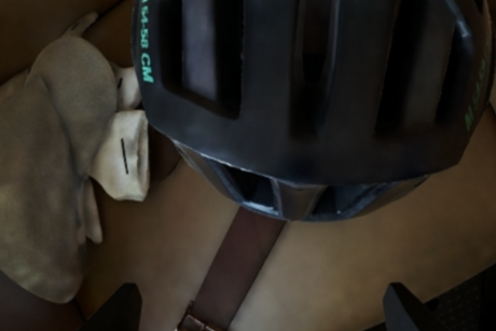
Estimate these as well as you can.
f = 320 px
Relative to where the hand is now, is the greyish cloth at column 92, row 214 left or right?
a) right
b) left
b
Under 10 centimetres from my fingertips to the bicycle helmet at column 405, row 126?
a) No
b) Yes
b
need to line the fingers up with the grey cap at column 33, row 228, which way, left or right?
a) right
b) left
b
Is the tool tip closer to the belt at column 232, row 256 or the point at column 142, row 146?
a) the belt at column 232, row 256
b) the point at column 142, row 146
a
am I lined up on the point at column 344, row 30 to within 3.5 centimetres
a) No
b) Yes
a
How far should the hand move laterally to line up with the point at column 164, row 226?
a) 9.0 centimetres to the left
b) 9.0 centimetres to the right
a
